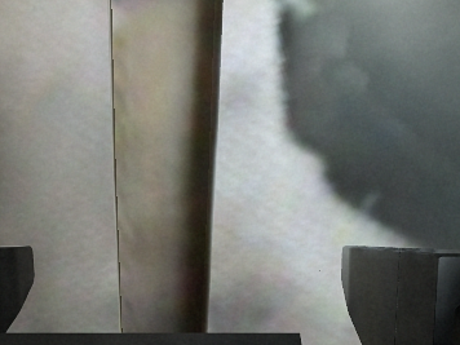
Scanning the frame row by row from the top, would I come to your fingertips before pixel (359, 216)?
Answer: no
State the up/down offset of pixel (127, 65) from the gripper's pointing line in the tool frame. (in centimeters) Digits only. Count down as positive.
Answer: -5.2
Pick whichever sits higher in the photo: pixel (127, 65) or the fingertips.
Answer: pixel (127, 65)
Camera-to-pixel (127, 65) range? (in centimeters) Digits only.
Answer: 20.6
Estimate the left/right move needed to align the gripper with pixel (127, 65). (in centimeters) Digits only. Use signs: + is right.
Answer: -1.7
